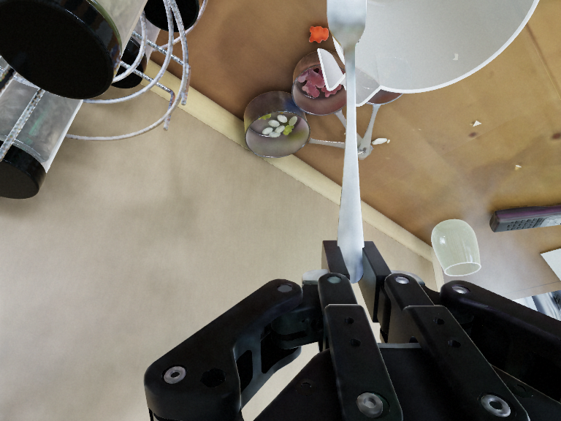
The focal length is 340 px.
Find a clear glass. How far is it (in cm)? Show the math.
Pixel: (453, 235)
Edge pixels: (449, 219), (461, 276)
Apparent size = √((461 - 449)² + (276 - 219)²) = 58 px
Actual size ≈ 11.3 cm
Distance = focal length × actual size / apparent size = 340 × 11.3 / 58 = 66.2 cm
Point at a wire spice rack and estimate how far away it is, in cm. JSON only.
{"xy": [185, 83], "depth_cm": 22.1}
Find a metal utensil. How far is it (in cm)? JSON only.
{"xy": [350, 228], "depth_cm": 15.9}
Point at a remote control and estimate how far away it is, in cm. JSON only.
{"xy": [504, 221], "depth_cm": 62.1}
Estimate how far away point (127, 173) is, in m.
0.323
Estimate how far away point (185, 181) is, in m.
0.365
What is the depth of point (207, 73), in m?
0.408
